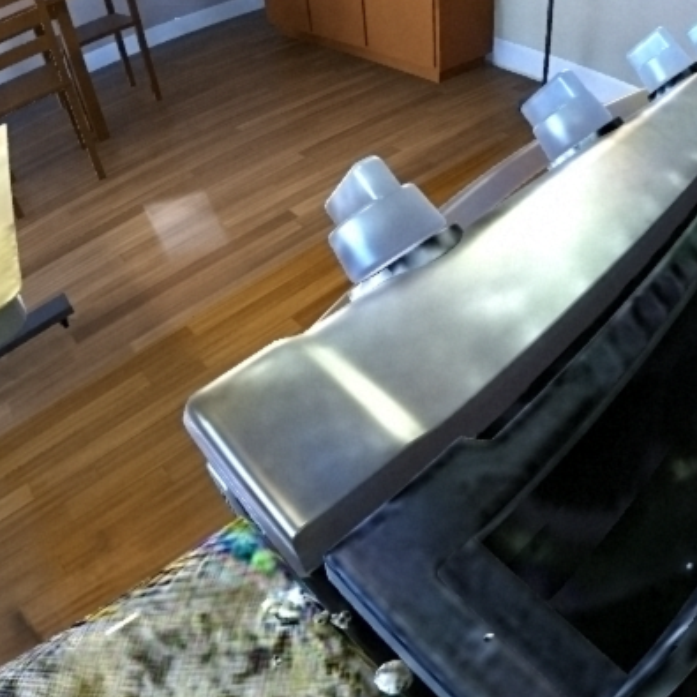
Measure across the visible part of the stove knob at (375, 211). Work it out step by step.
True size: about 3.7 cm
Edges: (330, 242), (415, 185)
Size in the image = sqrt((415 - 330)^2 + (242 - 185)^2) = 102 px
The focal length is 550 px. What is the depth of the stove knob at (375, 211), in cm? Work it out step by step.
Depth = focal length * true size / size in the image = 550 * 3.7 / 102 = 20.0 cm
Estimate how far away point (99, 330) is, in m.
1.52
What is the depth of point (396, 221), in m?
0.18
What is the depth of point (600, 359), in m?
0.13
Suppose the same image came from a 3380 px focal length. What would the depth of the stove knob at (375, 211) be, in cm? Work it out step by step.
Depth = focal length * true size / size in the image = 3380 * 3.7 / 102 = 122.6 cm
